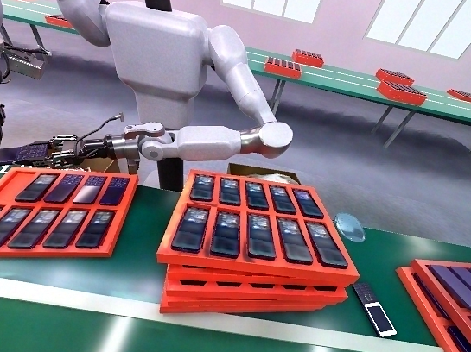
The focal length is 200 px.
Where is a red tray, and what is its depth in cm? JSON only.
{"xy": [164, 247], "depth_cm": 37.0}
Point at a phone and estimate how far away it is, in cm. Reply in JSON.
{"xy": [11, 155], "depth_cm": 45.9}
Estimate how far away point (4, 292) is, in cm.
44.2
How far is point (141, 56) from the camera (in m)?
0.628
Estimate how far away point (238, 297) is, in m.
0.420
